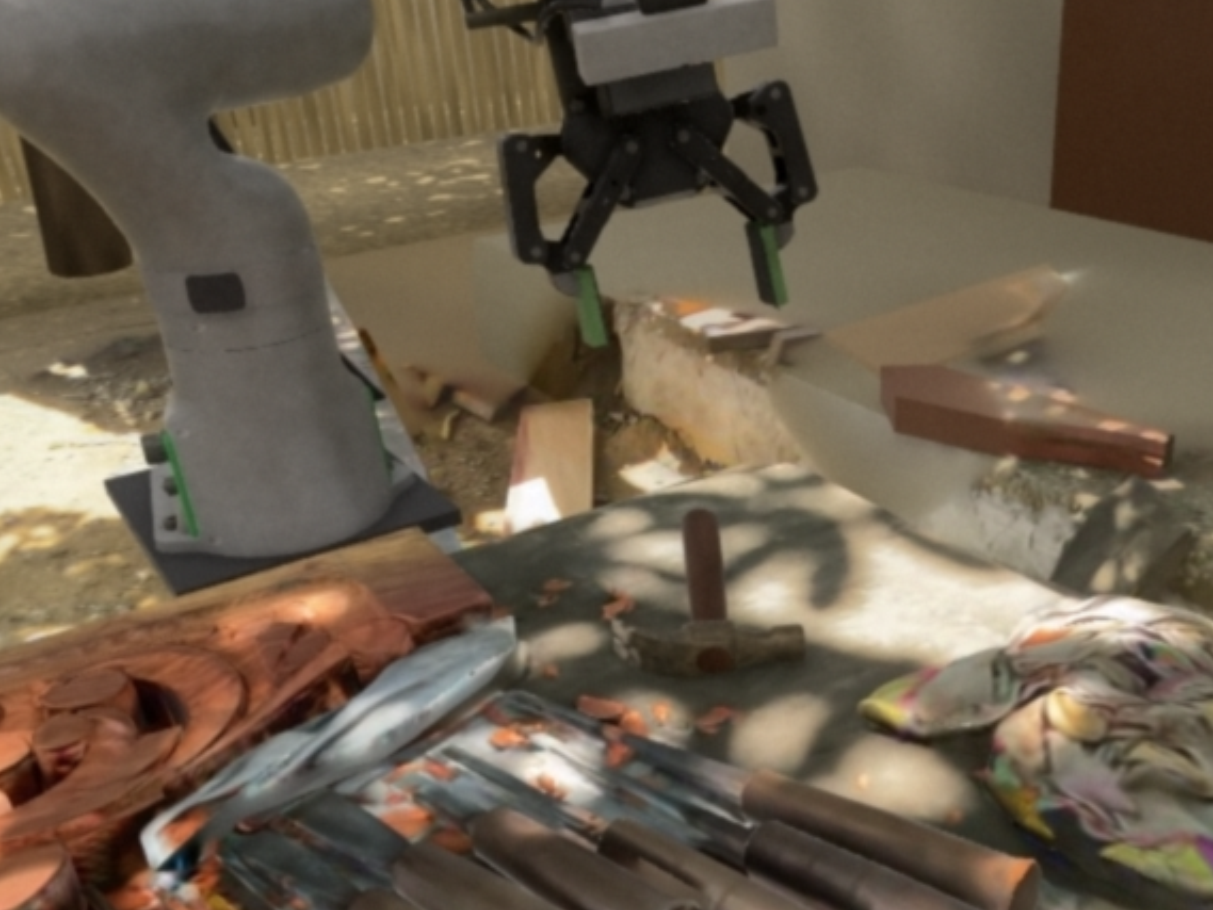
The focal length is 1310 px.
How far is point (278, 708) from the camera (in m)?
0.680
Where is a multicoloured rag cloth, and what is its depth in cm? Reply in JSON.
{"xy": [1137, 800], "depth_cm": 60.0}
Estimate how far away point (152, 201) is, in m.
0.784
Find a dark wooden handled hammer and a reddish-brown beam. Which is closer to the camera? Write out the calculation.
Dark wooden handled hammer: pixel (740, 646), depth: about 74.9 cm
Reddish-brown beam: pixel (1135, 457), depth: about 230.4 cm
Depths: 74.9 < 230.4
Closer: dark wooden handled hammer
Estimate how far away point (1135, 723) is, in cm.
63.5
